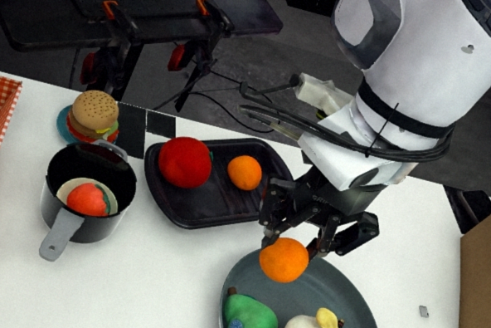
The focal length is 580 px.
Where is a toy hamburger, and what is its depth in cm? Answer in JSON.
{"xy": [99, 119], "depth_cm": 82.7}
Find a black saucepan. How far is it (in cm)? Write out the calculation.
Pixel: (89, 160)
Edge pixels: (86, 244), (89, 143)
Apparent span = √((89 − 86)² + (244 − 143)²) = 101 px
Actual span ≈ 13.2 cm
Depth = focal length × actual span / apparent span = 580 × 13.2 / 101 = 75.8 cm
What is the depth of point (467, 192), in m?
1.16
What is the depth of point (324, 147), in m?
0.52
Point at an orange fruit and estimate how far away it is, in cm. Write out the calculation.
Pixel: (281, 268)
Edge pixels: (265, 273), (304, 246)
Apparent span = √((304 − 265)² + (273 − 246)²) = 47 px
Actual span ≈ 5.6 cm
Depth = focal length × actual span / apparent span = 580 × 5.6 / 47 = 69.1 cm
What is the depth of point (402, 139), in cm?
51.6
